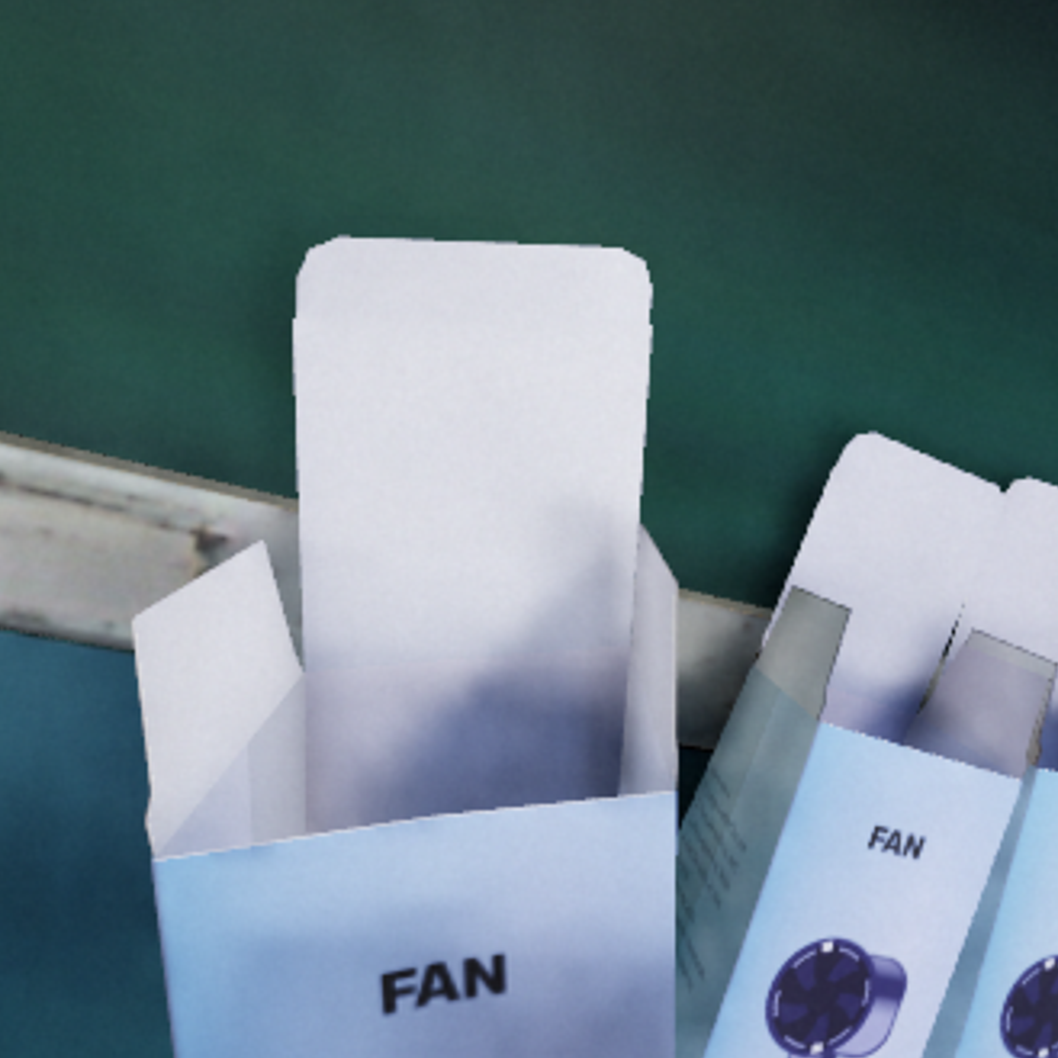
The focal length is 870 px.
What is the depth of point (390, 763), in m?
0.152
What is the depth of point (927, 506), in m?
0.241
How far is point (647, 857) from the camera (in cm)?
10.5
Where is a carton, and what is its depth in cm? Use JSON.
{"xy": [516, 818], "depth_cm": 10.0}
